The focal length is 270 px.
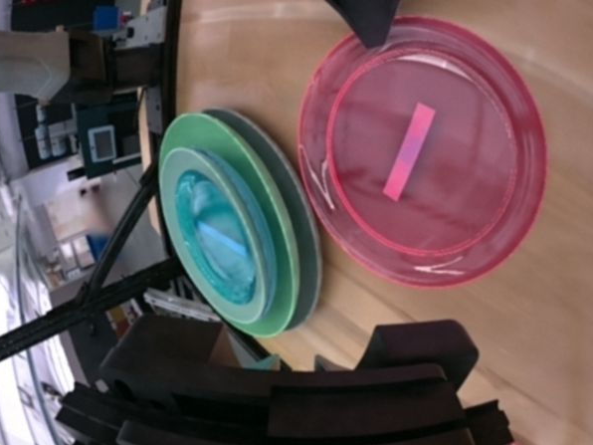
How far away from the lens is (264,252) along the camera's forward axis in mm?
218

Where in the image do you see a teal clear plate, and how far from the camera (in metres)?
(226,238), 0.279 metres

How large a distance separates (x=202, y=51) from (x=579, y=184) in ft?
1.133

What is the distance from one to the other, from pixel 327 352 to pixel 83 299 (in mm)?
386

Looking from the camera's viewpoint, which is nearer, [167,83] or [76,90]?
[76,90]

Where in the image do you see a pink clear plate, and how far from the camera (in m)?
(437, 183), 0.140 m

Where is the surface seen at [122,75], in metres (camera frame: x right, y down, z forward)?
(-0.212, -0.181, 0.255)

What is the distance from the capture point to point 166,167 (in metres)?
0.285

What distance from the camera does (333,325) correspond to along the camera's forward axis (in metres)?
0.258

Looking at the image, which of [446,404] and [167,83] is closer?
[446,404]

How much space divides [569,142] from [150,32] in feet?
1.455

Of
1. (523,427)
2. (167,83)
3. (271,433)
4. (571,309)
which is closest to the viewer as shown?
(271,433)

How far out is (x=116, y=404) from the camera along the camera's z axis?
3.3 cm

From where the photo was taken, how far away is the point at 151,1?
25.4 cm

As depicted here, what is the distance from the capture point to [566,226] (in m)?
0.097

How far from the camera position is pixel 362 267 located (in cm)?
20.9

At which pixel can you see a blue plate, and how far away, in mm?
(250, 197), 215 mm

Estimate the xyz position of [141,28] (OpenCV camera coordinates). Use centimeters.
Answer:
(-22.9, -29.0, 29.1)

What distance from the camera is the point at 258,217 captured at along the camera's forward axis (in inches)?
8.36

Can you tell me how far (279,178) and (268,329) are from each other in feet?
0.529
